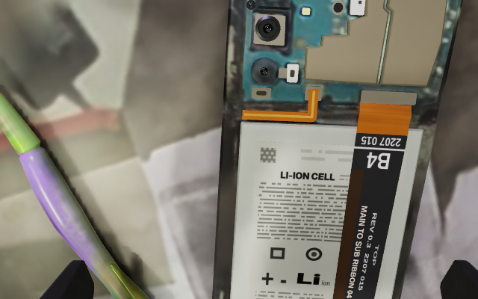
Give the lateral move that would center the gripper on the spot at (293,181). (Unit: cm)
Right 1.1 cm

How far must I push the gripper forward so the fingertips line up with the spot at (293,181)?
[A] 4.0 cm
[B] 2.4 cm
[A] 4.0 cm

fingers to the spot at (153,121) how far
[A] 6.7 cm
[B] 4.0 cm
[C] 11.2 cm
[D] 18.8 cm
[A] 6.7 cm

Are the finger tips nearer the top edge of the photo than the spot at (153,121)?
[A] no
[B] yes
[A] no

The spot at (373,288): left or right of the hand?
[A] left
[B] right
[B] right

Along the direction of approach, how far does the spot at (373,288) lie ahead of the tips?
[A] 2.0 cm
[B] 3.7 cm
[A] 2.0 cm

